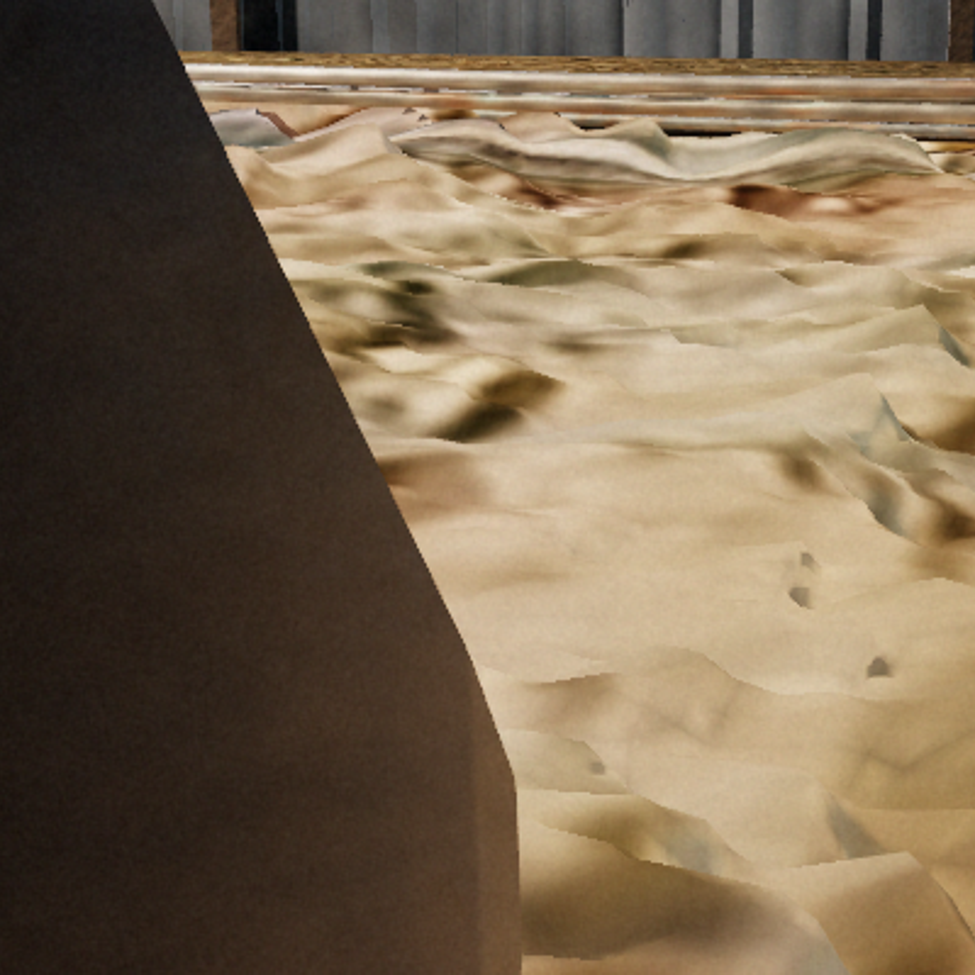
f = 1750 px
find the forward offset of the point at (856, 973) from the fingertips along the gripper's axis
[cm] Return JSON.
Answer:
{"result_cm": 7.2}
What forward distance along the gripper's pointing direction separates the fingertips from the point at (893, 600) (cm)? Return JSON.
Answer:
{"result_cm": 15.5}
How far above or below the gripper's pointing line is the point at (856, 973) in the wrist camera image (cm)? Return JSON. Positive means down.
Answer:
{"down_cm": 4.8}
